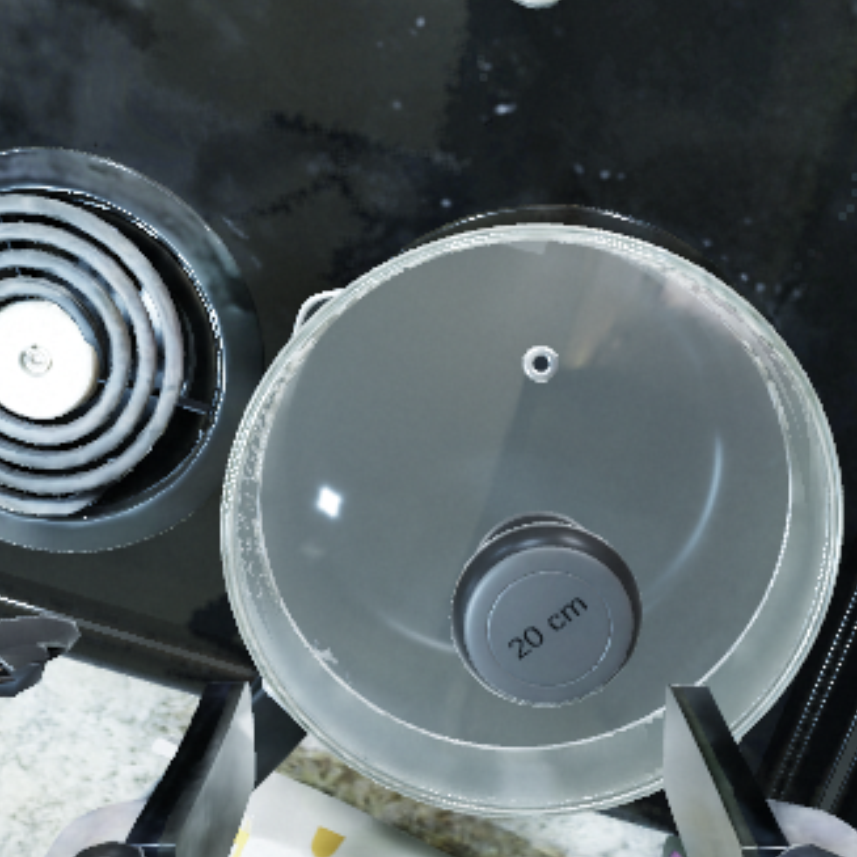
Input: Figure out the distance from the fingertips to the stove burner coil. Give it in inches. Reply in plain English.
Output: The gap is 10.8 in.
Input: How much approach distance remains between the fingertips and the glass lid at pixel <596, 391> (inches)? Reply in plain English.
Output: Close to 3.4 in.
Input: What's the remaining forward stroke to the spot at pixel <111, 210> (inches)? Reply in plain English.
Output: About 8.5 in along the axis.
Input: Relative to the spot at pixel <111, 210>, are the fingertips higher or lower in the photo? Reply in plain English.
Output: The fingertips are lower in the photo.
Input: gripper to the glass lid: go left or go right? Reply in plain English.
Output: That's right.
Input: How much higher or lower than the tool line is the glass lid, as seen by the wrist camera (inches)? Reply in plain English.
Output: Move 1.6 in up.
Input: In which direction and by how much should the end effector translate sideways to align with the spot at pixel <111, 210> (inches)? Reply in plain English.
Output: Estimate: 6.1 in left.
